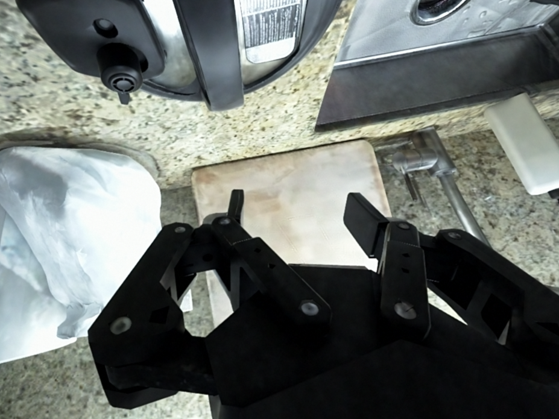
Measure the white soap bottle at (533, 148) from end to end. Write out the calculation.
Actual span ~ 17.7 cm
Edges: (506, 100), (556, 188)
Apparent span = sqrt((556 - 506)**2 + (188 - 100)**2) = 101 px
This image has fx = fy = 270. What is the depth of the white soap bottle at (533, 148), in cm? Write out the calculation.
Distance from the camera = focal length * actual span / apparent span = 270 * 17.7 / 101 = 47.3 cm
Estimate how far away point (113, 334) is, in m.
0.07
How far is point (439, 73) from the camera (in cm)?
53.3
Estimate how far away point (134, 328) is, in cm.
6.9
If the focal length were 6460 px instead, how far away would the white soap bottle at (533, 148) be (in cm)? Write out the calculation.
Distance from the camera = focal length * actual span / apparent span = 6460 * 17.7 / 101 = 1132.1 cm
